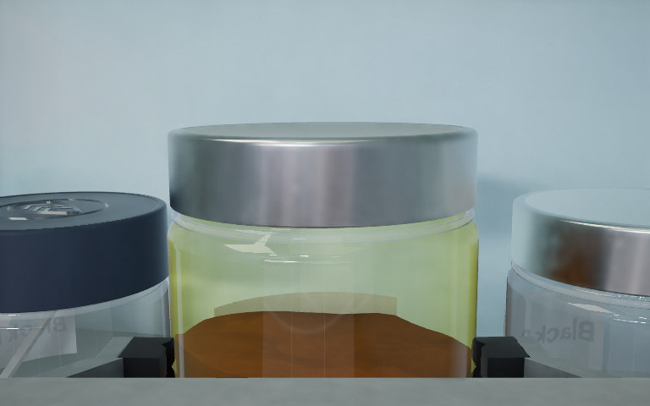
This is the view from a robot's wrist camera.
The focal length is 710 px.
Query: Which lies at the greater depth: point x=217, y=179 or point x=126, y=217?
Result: point x=126, y=217
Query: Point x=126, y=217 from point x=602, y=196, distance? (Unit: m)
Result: 0.161
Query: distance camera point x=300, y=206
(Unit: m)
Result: 0.146
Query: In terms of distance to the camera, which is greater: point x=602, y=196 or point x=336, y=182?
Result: point x=602, y=196
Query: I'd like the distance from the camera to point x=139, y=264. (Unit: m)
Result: 0.250
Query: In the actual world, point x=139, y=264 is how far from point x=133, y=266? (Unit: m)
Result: 0.003
